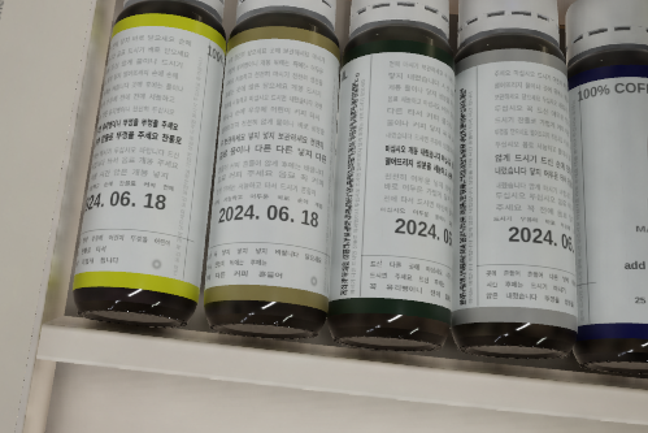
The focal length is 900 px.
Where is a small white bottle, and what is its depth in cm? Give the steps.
Location: (388, 288)
Opposite edges: (387, 351), (405, 23)
Size in pixels = sqrt((405 - 387)**2 + (351 - 23)**2) = 328 px
Real size ~ 6.5 cm
Distance = focal length * real size / size in pixels = 900 * 6.5 / 328 = 17.8 cm
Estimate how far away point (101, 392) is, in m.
0.180
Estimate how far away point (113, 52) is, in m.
0.184
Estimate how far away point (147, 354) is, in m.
0.160
